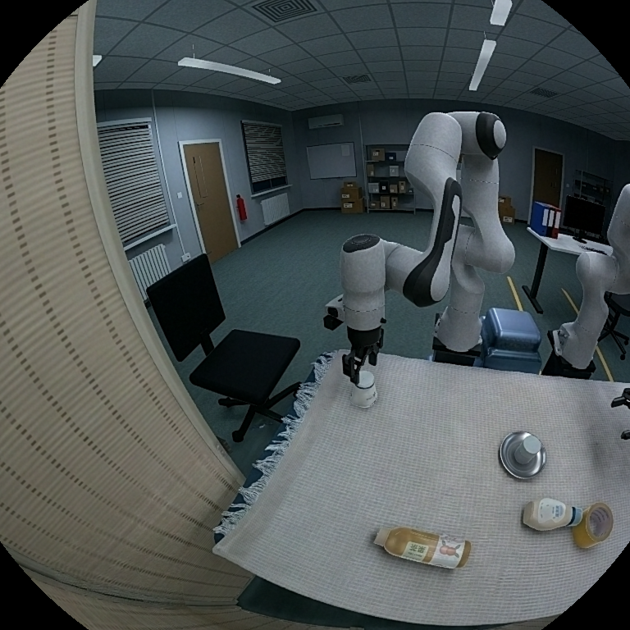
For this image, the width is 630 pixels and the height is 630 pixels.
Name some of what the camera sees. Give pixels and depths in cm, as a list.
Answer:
- amber juice bottle [449, 553]: 28.7 cm
- white container [363, 394]: 65.7 cm
- mayonnaise bottle [537, 512]: 29.4 cm
- office chair [237, 373]: 127.2 cm

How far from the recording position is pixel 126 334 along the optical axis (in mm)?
309

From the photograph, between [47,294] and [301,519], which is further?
[301,519]

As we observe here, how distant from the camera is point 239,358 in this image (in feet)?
4.51

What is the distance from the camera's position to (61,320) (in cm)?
22.1

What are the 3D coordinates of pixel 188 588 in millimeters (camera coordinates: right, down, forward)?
(-362, 782, 409)

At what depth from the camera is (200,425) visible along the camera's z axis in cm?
45.3

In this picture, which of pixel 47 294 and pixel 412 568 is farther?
pixel 412 568

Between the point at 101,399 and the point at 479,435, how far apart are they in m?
0.78

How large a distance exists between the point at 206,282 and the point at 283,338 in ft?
1.75

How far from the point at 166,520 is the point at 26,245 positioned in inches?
21.50

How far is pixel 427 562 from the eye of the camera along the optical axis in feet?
0.97

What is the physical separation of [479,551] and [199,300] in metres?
1.51

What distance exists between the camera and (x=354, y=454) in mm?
561

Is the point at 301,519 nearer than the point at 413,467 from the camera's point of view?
Yes

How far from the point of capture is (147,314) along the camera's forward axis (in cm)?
33.3

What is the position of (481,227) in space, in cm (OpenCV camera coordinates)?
(43.0, -22.6, 57.4)

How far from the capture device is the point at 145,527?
12.92 inches
